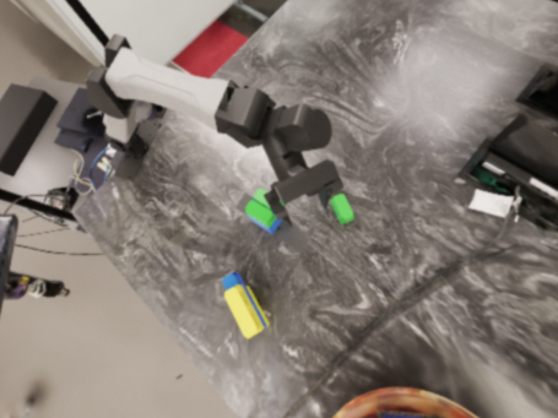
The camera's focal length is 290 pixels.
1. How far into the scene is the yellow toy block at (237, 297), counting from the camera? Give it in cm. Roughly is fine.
57 cm from the camera.
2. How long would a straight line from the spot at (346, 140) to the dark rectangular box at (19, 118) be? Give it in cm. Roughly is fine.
I'd say 131 cm.
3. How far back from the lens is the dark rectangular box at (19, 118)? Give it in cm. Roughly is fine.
It's 109 cm away.
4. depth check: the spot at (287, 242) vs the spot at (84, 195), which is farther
I think the spot at (84, 195).
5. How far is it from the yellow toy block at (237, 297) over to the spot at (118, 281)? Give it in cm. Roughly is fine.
roughly 149 cm
